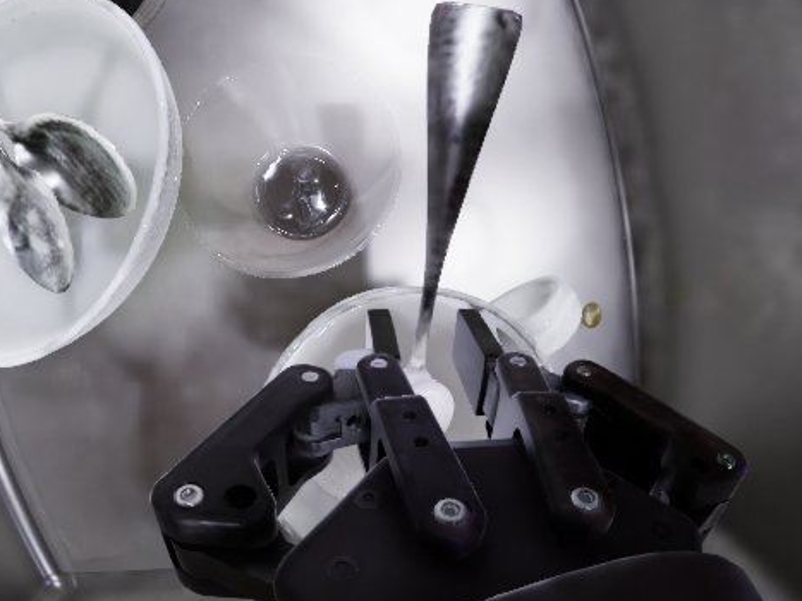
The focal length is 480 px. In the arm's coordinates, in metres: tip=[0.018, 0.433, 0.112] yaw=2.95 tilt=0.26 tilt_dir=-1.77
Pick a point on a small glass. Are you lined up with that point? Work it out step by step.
Small glass: pixel (291, 201)
Where the gripper would land: (409, 323)
Error right in the image ≈ -0.050 m
Error up in the image ≈ 0.051 m
Image right, in the arm's axes = (cos(yaw), sin(yaw)) = (cos(2.95), sin(2.95)) = (-0.982, 0.190)
Image up, in the arm's axes = (-sin(yaw), cos(yaw)) = (-0.190, -0.982)
Move = error right × image right + error up × image up = -0.050 × (-0.982, 0.190) + 0.051 × (-0.190, -0.982) = (0.039, -0.060) m
Target = tip + move = (0.018, 0.433) + (0.039, -0.060) = (0.057, 0.373) m
Distance to move = √(0.039² + (-0.060)²) = 0.072 m
Lined up (within 0.02 m)? 0.072 ≥ 0.02, so no
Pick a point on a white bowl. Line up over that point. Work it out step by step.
White bowl: pixel (72, 232)
Where the gripper would land: (409, 323)
Error right in the image ≈ -0.136 m
Error up in the image ≈ 0.043 m
Image right, in the arm's axes = (cos(yaw), sin(yaw)) = (cos(2.95), sin(2.95)) = (-0.982, 0.190)
Image up, in the arm's axes = (-sin(yaw), cos(yaw)) = (-0.190, -0.982)
Move = error right × image right + error up × image up = -0.136 × (-0.982, 0.190) + 0.043 × (-0.190, -0.982) = (0.125, -0.068) m
Target = tip + move = (0.018, 0.433) + (0.125, -0.068) = (0.143, 0.365) m
Distance to move = √(0.125² + (-0.068)²) = 0.142 m
Already lined up (within 0.02 m)? 0.142 ≥ 0.02, so no
